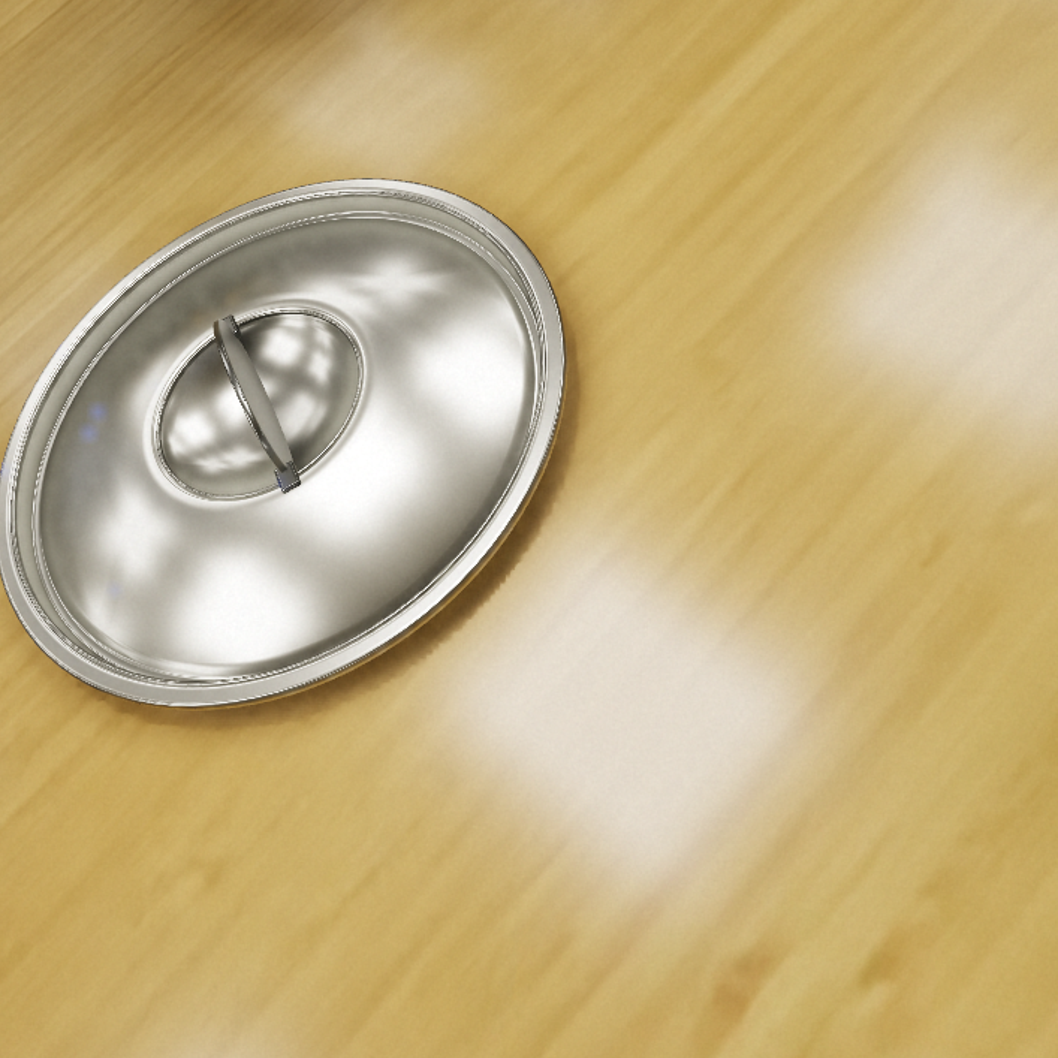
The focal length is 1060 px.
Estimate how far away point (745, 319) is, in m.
0.195
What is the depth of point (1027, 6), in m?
0.212
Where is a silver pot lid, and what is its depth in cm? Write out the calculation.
Location: (412, 361)
Edges: (28, 634), (533, 254)
Apparent span = sqrt((533 - 28)^2 + (634 - 254)^2) = 632 px
True span ≈ 12.0 cm
Depth = focal length * true span / apparent span = 1060 * 12.0 / 632 = 20.1 cm
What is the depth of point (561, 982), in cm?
14.9
